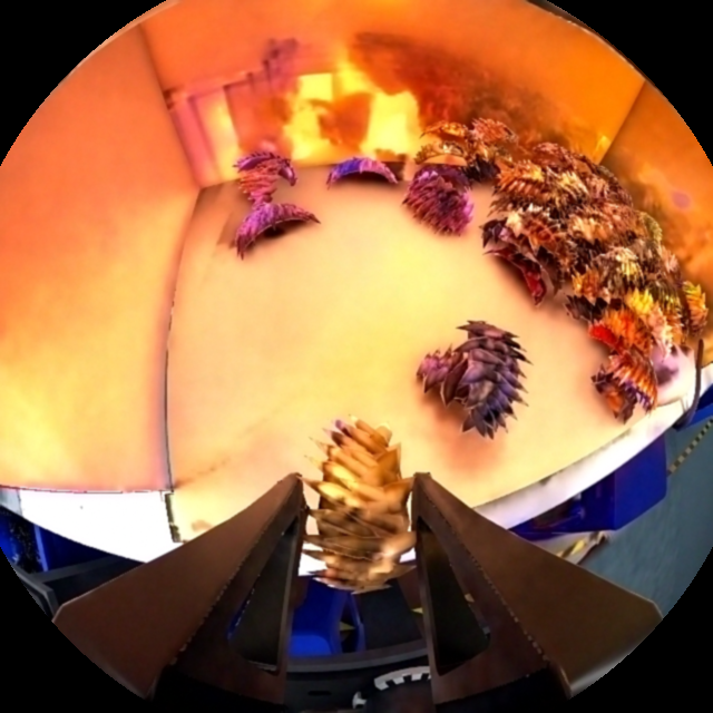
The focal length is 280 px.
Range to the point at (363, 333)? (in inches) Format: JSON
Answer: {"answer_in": 6.9}
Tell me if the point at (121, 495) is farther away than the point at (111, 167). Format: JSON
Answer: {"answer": true}
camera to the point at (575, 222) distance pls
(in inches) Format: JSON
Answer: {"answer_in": 5.9}
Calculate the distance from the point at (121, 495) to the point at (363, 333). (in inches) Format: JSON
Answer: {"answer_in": 8.8}
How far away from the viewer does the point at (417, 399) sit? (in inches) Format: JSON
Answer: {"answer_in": 6.4}
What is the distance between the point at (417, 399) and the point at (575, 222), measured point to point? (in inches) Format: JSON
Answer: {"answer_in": 7.2}
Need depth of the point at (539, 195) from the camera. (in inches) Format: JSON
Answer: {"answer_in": 5.9}
